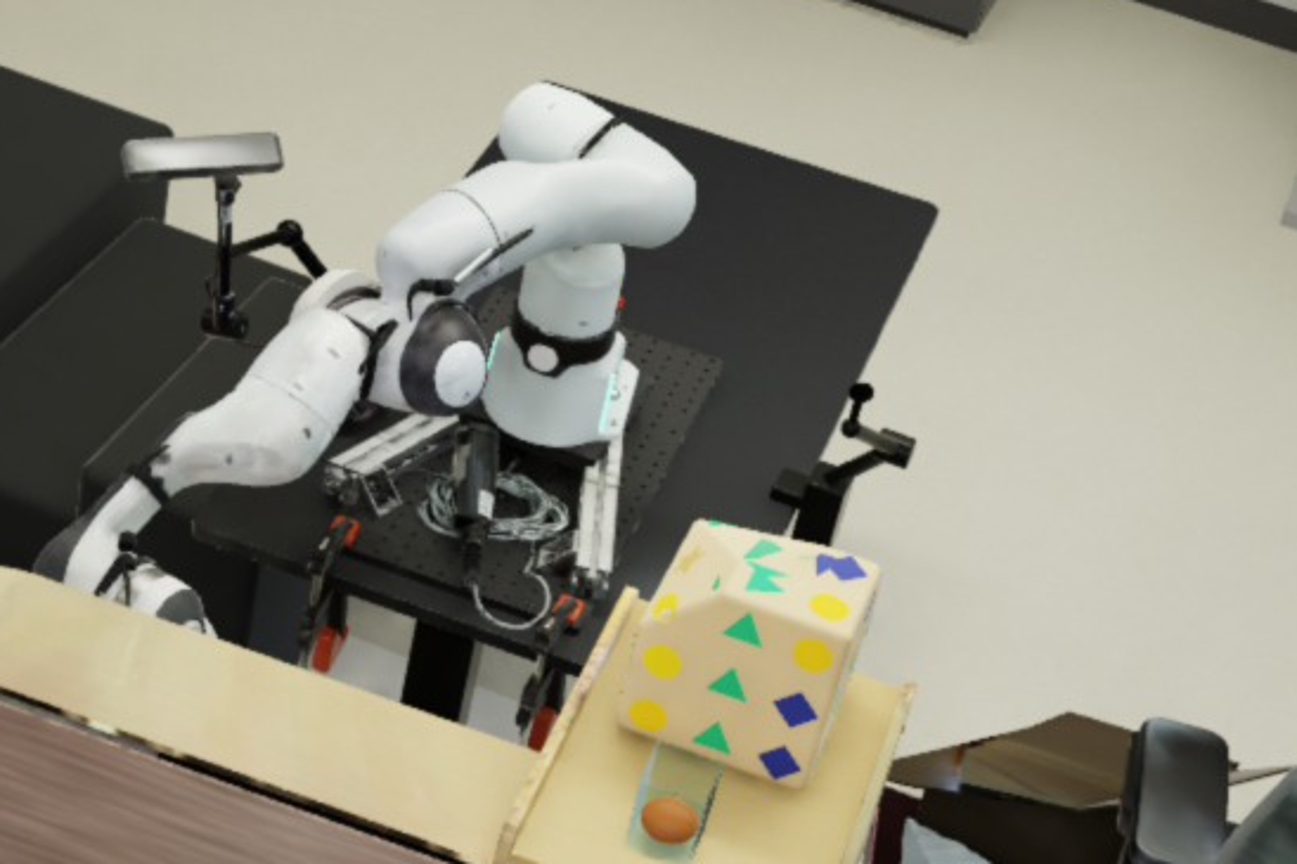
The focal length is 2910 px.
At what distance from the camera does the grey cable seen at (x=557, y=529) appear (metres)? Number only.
3.24
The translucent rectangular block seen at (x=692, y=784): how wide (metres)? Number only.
0.06
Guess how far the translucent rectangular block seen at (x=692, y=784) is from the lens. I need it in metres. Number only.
2.45
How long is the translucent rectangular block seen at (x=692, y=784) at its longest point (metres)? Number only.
0.09
